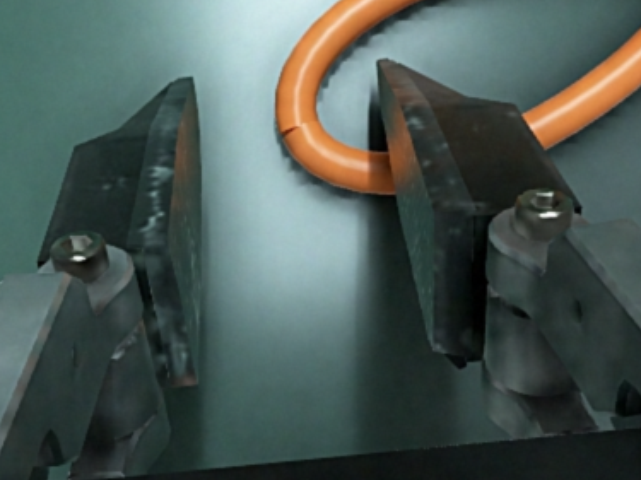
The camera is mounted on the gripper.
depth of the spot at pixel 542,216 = 0.077 m
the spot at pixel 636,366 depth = 0.060 m
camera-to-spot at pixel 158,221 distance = 0.089 m
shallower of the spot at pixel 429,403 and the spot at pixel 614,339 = the spot at pixel 614,339
